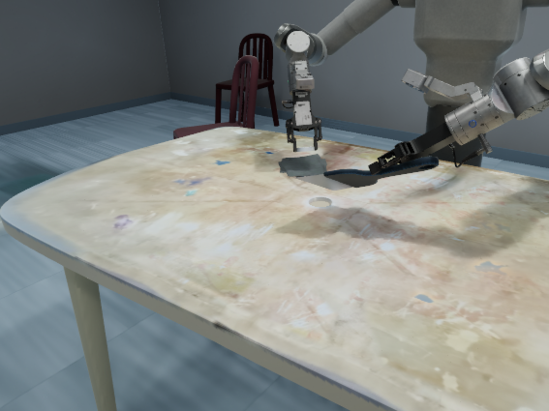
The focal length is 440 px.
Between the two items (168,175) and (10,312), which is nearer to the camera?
(168,175)

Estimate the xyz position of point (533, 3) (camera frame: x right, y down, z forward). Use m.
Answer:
(0.622, -0.486, 0.994)

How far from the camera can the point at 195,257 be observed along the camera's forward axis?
767mm

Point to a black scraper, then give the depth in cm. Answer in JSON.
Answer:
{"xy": [337, 181], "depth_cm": 82.2}

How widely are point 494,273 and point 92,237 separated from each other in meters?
0.716

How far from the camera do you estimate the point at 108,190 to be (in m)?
1.059

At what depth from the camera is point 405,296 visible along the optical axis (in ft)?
2.101

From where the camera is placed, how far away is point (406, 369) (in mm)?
518

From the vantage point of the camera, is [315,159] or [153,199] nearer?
[153,199]

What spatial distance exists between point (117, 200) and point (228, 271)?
1.339 feet

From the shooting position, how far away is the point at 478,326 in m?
0.575

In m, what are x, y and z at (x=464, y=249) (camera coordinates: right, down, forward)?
(0.330, 0.077, 0.744)

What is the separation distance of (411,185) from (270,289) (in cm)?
49.8

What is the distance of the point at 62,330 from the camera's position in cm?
171.2

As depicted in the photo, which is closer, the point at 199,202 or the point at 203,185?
the point at 199,202

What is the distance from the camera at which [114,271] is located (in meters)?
0.746

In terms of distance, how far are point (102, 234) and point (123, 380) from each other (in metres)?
0.815

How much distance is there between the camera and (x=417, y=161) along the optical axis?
0.721 meters
